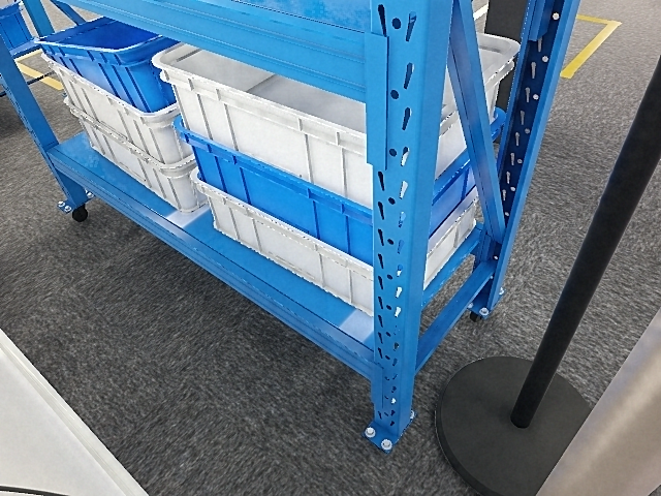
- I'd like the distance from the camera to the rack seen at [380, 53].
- Around 42.3 cm.
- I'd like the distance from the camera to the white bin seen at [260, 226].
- Around 93.9 cm.
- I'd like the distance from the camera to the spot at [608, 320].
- Around 115.1 cm.
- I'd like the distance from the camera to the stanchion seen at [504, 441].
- Around 92.8 cm.
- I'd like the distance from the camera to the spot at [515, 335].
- Around 114.0 cm.
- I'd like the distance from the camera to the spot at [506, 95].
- Around 156.3 cm.
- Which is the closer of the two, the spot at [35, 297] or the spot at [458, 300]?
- That would be the spot at [458, 300].
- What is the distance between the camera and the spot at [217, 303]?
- I'd say 127.1 cm.
